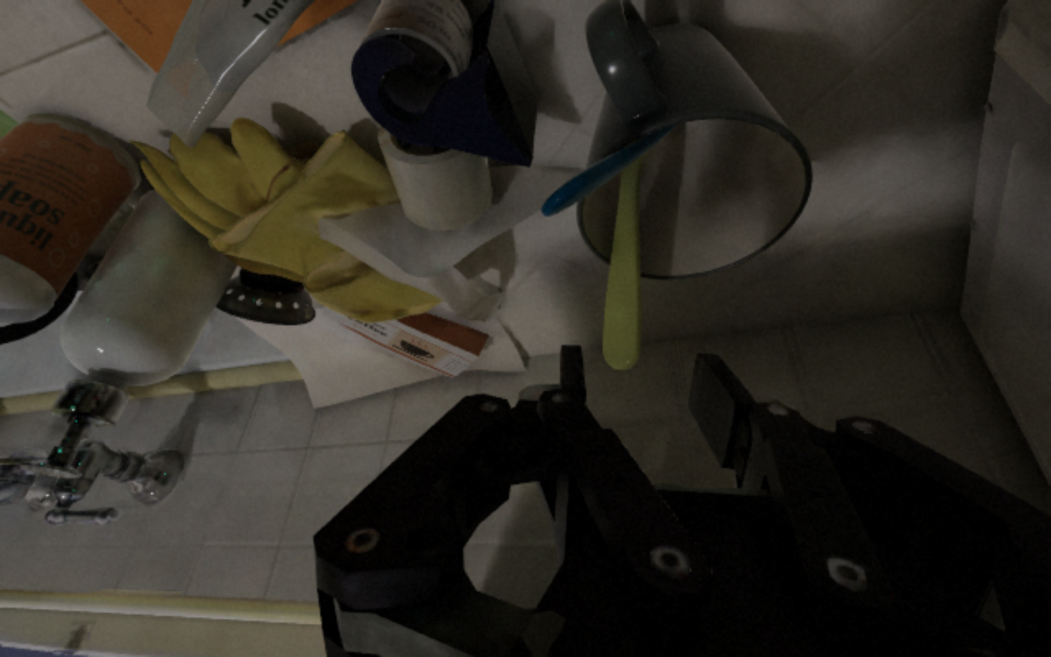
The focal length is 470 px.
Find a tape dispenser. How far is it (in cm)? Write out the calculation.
Location: (409, 104)
Edges: (351, 68), (531, 85)
Span in the image = sqrt((531 - 351)**2 + (85 - 68)**2) = 181 px
Real span ~ 9.3 cm
Depth = focal length * real span / span in the image = 470 * 9.3 / 181 = 24.1 cm
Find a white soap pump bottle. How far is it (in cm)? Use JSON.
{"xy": [143, 275], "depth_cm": 30.7}
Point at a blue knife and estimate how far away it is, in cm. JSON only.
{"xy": [614, 166], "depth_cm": 16.3}
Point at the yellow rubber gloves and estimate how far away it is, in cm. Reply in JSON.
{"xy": [255, 224], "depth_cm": 30.9}
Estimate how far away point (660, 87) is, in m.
0.191
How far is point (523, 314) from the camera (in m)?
0.469
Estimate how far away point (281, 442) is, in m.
0.587
